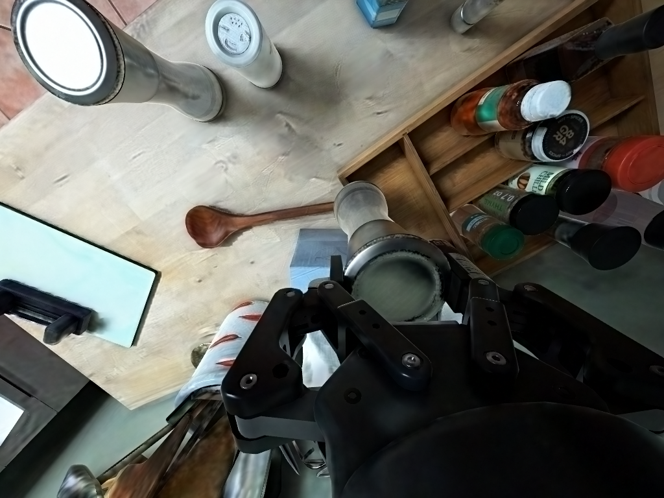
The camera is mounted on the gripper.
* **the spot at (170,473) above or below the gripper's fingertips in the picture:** below
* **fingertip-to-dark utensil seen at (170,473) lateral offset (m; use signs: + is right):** -0.22
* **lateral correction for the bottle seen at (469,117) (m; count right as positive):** +0.13
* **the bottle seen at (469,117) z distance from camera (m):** 0.30
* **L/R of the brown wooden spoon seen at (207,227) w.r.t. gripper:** left
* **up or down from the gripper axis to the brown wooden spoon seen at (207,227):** down
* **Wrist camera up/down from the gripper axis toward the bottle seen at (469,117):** up
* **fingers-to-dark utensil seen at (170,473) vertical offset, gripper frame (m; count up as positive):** -0.27
